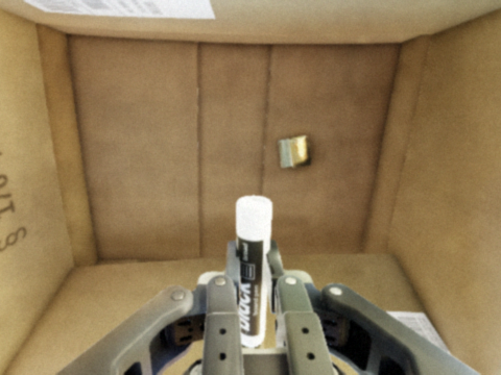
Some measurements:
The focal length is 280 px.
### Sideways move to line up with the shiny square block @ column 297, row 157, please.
Should be 3.2 in right.

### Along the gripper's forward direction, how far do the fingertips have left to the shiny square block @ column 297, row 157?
Still 10.2 in.

